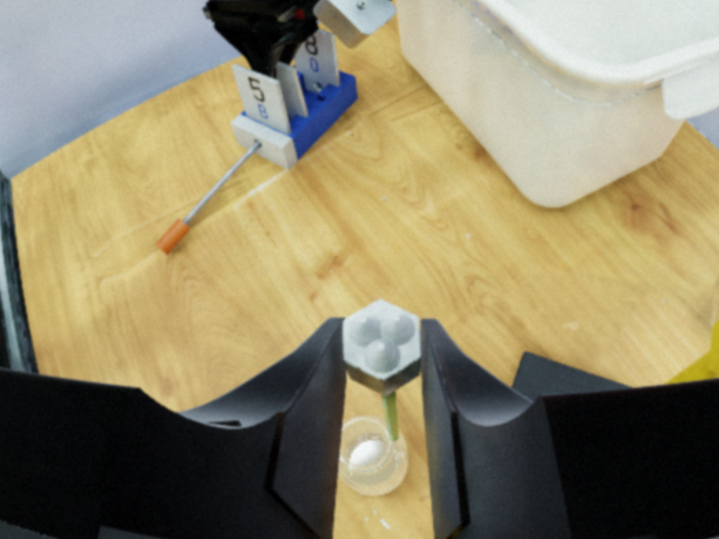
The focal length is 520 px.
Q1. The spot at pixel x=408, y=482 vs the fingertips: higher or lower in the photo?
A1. Lower.

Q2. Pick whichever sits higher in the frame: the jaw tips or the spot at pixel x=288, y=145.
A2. The spot at pixel x=288, y=145.

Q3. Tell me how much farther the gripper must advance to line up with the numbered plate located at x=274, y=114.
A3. 12.2 inches.

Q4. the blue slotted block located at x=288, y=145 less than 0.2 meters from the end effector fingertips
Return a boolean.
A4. False

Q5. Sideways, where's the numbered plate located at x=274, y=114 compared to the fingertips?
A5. Left by 4.5 inches.

